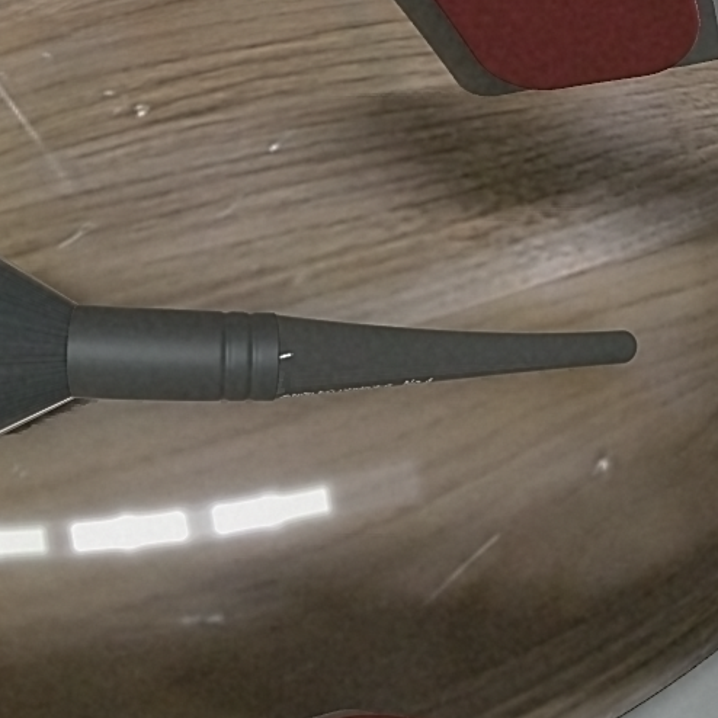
what is distance of the spot at <539, 76> to the camera
1. 13 cm 2. 7 cm
2
Guess how far the spot at <218, 271> is from the lens.
1. 7 cm 2. 4 cm 3. 12 cm
3
How far does the spot at <230, 650> lie from the point of view of this shot?
1. 11 cm 2. 5 cm 3. 3 cm 4. 7 cm
1
What's the distance to the spot at <413, 544> from the camera position?
1. 12 cm 2. 8 cm
1
Can you see whether the spot at <627, 119> or the spot at <320, 461> is farther from the camera?
1. the spot at <627, 119> 2. the spot at <320, 461>
1
Can you estimate how far the spot at <539, 76> is from the spot at <320, 461>?
1. 15 cm 2. 8 cm
2
